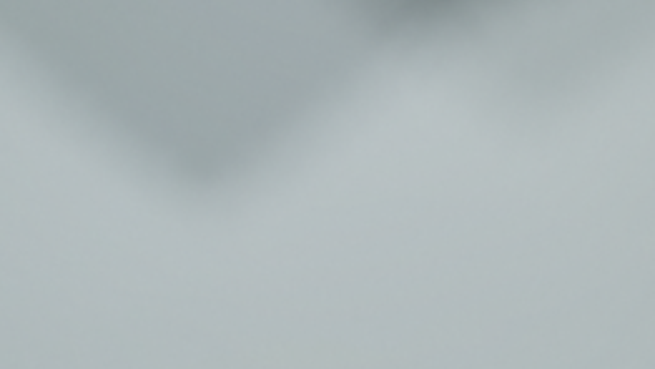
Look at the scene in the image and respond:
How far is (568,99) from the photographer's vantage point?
0.849 ft

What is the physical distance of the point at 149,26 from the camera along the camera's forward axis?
0.838 ft

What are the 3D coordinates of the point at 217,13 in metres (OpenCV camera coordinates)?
(-0.020, -0.031, 0.254)

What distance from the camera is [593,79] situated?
25.7cm

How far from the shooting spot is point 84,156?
10.53 inches

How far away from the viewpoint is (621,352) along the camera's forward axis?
0.927 feet

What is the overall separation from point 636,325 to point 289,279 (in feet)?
0.225

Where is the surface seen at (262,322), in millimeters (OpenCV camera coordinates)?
(-13, 27, 282)

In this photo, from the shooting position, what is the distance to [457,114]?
26.1 centimetres

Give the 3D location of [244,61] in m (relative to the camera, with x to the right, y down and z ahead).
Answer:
(-0.015, -0.023, 0.258)

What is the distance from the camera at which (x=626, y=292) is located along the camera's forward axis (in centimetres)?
27.6

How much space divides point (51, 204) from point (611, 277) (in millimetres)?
109

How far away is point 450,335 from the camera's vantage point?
282 millimetres

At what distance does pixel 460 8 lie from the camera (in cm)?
25.2
